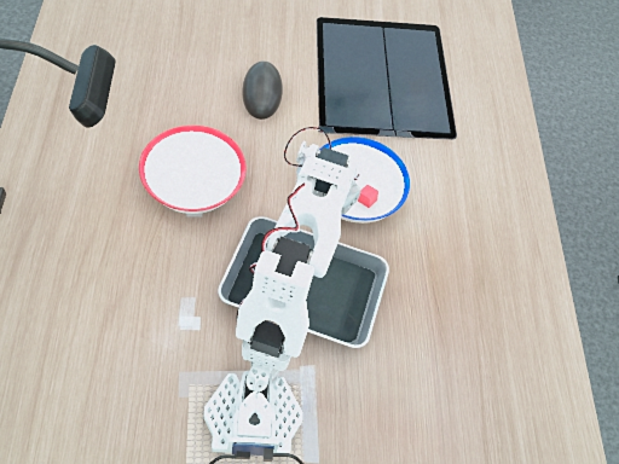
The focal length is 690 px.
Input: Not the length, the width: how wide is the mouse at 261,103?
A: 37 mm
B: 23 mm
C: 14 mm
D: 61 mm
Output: D
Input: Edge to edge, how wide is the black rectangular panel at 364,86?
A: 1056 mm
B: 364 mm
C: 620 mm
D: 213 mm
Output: D
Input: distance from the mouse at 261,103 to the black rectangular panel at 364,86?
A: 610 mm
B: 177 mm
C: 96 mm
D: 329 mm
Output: B
